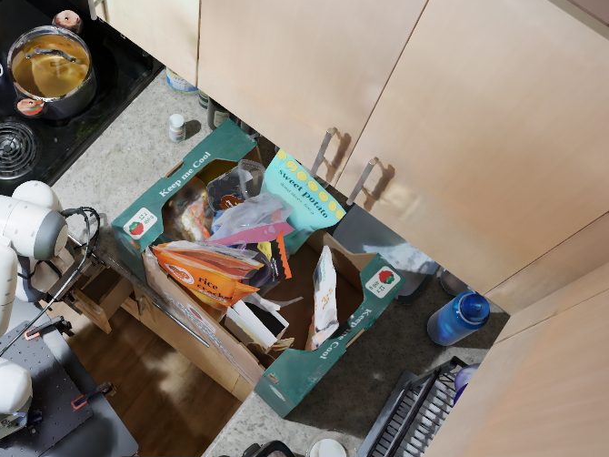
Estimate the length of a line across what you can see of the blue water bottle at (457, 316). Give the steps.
Physical size: about 9.2 cm
Edges: (447, 304), (470, 333)
Apparent size = sqrt((470 - 447)^2 + (333 - 304)^2) = 37 px
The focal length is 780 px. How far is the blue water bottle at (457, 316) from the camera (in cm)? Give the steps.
Depth = focal length * physical size / apparent size = 780 * 9.2 / 37 = 193.9 cm
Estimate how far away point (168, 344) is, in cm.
292.5
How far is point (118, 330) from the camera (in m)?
2.926
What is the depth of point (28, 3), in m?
2.326
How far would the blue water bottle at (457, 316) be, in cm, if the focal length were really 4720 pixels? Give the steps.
Depth = focal length * physical size / apparent size = 4720 * 9.2 / 37 = 1173.6 cm
